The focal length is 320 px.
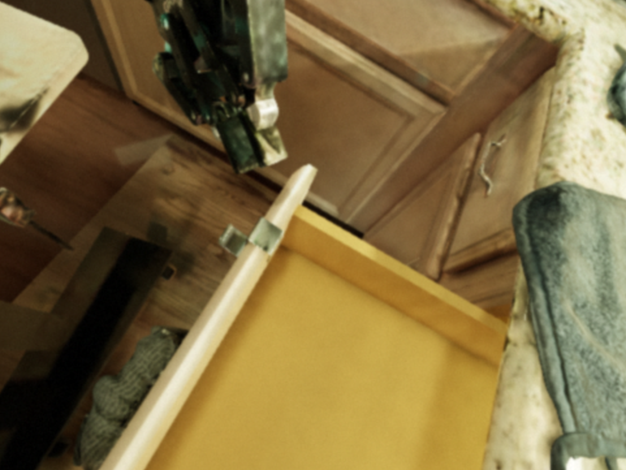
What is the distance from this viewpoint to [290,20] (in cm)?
60.6

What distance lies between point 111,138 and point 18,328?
754 mm

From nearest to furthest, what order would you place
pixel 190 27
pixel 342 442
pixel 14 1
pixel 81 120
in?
1. pixel 190 27
2. pixel 342 442
3. pixel 14 1
4. pixel 81 120

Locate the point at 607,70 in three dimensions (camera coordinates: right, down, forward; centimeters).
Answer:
(36.7, -20.4, 39.3)

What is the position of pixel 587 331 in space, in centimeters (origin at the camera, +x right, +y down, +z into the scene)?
(20.6, 7.2, 23.9)

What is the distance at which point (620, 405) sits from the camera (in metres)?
0.217

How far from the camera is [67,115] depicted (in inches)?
45.38

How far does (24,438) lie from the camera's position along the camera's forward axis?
747 millimetres

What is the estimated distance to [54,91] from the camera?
1.171 feet

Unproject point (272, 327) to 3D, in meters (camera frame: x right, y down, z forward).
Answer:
(-0.044, 0.101, 0.352)

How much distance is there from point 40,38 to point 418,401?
58.9 cm

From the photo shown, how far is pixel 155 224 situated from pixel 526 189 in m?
1.063

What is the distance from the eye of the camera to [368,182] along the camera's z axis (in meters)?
0.882

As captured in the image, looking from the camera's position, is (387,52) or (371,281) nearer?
(371,281)

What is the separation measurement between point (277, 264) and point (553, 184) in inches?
11.44

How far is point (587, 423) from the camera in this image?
0.681 ft

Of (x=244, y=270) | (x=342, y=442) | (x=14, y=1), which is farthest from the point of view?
(x=14, y=1)

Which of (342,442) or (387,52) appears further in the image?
(387,52)

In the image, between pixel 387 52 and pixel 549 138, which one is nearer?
pixel 549 138

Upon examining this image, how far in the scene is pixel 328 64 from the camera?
0.641 metres

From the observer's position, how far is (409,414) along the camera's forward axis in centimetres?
35.5

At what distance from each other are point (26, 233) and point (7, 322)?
517 mm

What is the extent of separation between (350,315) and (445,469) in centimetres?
18.6
